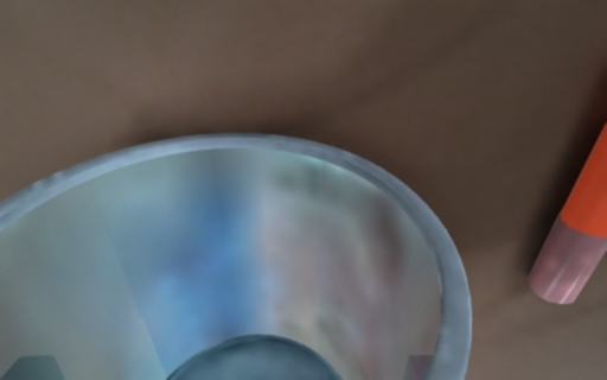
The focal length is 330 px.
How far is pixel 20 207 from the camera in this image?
6.5cm

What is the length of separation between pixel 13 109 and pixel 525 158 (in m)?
0.150

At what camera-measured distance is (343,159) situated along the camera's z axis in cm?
8.3

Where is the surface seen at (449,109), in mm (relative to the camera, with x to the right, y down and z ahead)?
(41, -23, 92)

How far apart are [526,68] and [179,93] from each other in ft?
0.307

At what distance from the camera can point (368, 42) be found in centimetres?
8.3

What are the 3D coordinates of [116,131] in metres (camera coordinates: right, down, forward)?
(-0.054, -0.017, 0.095)

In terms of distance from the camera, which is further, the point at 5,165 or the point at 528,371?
the point at 528,371

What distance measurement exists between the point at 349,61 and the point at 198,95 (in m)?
0.042

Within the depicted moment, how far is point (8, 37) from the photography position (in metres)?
0.082

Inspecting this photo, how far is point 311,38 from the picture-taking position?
0.082 meters

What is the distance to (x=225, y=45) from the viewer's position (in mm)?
83

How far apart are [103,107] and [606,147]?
0.140m

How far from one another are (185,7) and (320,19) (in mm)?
33

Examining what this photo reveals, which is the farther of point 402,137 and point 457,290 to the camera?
point 402,137

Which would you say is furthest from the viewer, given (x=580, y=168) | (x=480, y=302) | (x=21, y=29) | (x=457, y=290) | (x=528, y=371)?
(x=528, y=371)

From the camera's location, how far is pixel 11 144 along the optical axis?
9.7 centimetres

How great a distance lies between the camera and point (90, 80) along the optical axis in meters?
0.087

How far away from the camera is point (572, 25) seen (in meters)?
0.081

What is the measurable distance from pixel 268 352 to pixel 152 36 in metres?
0.125

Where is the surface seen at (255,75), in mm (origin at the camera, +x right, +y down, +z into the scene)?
(-13, -31, 87)

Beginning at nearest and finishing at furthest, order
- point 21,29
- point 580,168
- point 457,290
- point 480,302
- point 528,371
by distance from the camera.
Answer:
point 457,290 < point 21,29 < point 580,168 < point 480,302 < point 528,371

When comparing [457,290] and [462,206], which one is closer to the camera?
[457,290]
